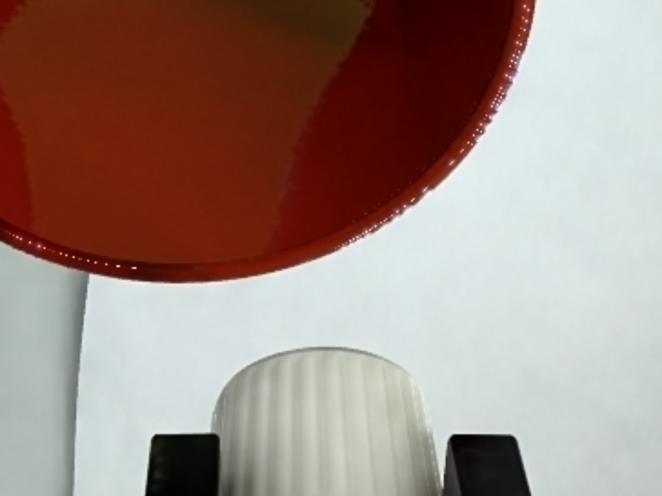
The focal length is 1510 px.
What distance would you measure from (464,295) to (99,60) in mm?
149

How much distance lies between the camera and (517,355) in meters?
0.382

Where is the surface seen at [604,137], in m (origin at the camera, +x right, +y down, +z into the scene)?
(0.061, -0.025, 0.340)

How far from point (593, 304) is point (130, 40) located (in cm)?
16.4

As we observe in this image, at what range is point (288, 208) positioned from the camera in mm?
218

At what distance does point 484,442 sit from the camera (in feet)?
0.509

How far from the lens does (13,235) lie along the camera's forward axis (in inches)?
8.11

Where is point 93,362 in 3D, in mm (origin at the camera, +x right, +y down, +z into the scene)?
(-58, 28, 367)

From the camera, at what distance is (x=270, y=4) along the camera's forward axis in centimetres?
25.8

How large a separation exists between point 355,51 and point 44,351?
16.6 centimetres

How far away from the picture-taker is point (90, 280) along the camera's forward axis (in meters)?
0.349

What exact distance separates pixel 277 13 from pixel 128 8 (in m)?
0.026

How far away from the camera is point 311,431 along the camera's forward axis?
158mm

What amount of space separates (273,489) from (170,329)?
0.213 metres

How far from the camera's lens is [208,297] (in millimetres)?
359

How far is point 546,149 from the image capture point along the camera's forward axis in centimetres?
34.1

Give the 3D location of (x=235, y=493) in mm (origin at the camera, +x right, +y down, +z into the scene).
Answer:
(-10, 26, 157)

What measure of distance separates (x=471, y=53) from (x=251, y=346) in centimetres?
17.9
